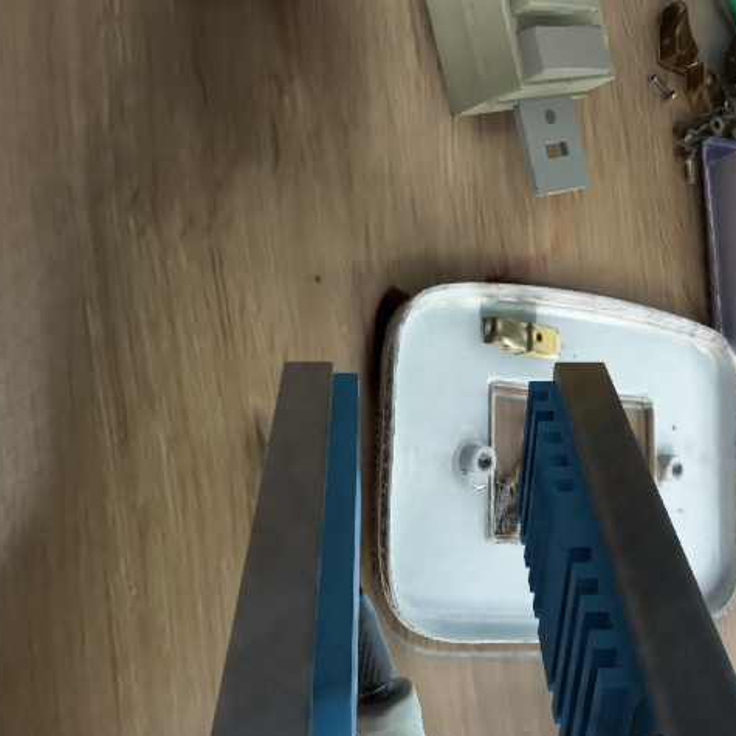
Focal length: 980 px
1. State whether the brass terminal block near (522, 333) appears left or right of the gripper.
right
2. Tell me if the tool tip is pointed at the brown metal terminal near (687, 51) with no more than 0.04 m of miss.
no
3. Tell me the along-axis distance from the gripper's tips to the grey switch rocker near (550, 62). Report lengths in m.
approx. 0.134 m
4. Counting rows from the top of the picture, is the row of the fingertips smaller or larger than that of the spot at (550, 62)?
larger
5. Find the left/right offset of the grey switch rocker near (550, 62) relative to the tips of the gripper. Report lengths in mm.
right: 33 mm
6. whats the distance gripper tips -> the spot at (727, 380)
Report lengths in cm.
approx. 20.7 cm
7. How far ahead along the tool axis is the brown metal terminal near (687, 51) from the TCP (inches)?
approx. 8.4 in
